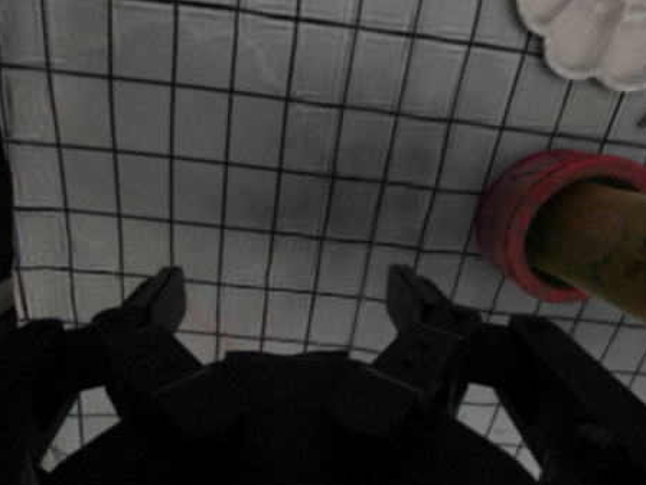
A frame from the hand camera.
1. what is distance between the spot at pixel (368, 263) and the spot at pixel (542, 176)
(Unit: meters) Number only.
0.129
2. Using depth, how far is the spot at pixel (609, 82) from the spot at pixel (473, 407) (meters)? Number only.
0.282
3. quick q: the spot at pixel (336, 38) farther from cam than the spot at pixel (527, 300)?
no
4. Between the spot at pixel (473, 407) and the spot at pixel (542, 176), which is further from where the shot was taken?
spot at pixel (473, 407)
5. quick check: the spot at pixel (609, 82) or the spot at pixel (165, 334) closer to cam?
spot at pixel (165, 334)
